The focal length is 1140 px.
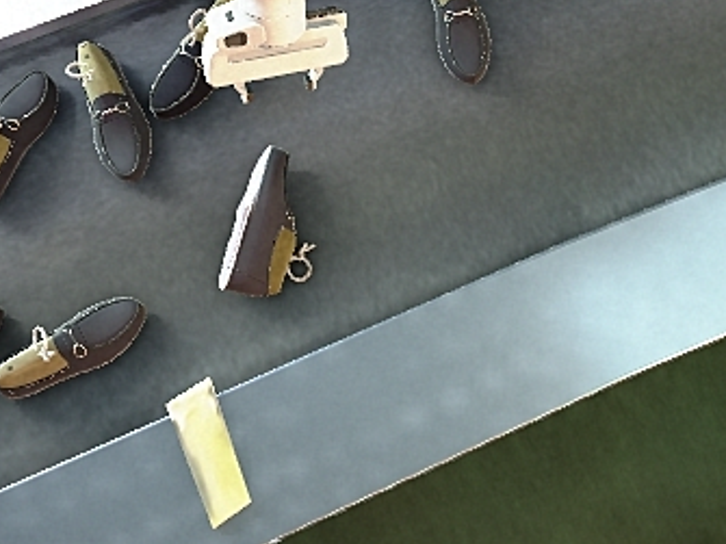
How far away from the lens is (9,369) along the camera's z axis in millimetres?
1719

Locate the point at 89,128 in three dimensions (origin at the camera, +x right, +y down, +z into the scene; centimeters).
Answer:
(-43.5, -23.2, 187.8)

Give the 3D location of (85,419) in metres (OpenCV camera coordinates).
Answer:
(-0.408, 0.216, 1.781)

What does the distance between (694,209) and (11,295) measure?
41.97 inches

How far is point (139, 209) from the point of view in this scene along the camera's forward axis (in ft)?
6.05

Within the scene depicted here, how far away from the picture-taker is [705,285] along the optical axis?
67.83 inches

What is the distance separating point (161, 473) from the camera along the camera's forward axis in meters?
1.73

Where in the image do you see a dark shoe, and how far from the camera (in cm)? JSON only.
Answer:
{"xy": [274, 237], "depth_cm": 175.9}

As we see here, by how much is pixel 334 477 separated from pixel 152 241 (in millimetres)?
468

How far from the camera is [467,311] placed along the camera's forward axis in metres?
1.74

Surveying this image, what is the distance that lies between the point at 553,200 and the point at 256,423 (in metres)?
0.57

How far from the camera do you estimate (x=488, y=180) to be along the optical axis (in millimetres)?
1810

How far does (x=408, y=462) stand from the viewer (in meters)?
1.70

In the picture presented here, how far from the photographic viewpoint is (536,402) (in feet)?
5.60

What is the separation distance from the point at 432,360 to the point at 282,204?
1.084 ft
